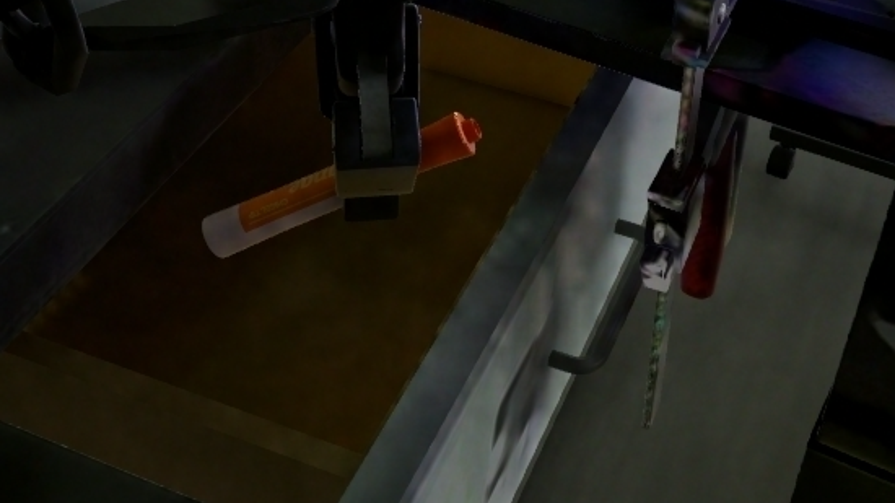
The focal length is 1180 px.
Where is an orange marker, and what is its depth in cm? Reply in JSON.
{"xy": [272, 214], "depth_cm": 46.9}
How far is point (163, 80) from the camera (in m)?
0.51
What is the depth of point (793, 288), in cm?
162.7
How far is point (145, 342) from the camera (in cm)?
60.8
